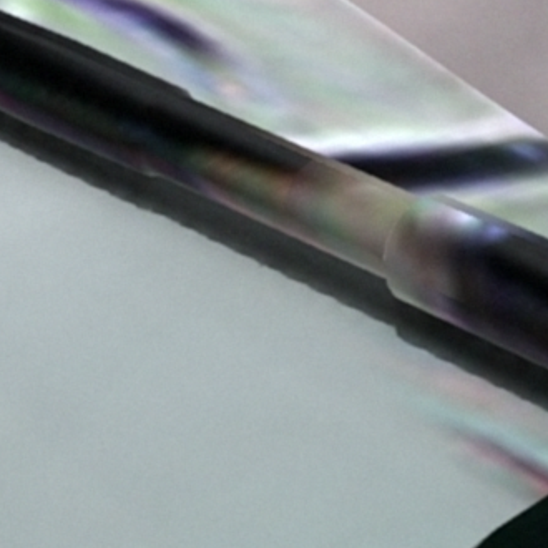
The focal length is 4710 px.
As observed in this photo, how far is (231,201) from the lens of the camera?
0.540 m

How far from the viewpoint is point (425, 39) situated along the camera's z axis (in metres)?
0.602

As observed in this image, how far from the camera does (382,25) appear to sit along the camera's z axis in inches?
23.71

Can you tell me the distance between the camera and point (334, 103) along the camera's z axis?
57.9 centimetres

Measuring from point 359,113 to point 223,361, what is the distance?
69 millimetres

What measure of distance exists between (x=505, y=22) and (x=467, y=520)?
134 mm

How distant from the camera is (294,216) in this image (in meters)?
0.532

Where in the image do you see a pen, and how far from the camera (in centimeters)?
(241, 156), 53.8 centimeters

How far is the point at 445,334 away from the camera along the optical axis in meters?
0.526

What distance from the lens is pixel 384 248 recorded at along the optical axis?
1.719ft

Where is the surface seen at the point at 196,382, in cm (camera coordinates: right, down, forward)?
(-0.8, 1.2, 51.2)

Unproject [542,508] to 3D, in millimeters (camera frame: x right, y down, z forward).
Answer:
(16, 14, 279)

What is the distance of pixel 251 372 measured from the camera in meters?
0.515
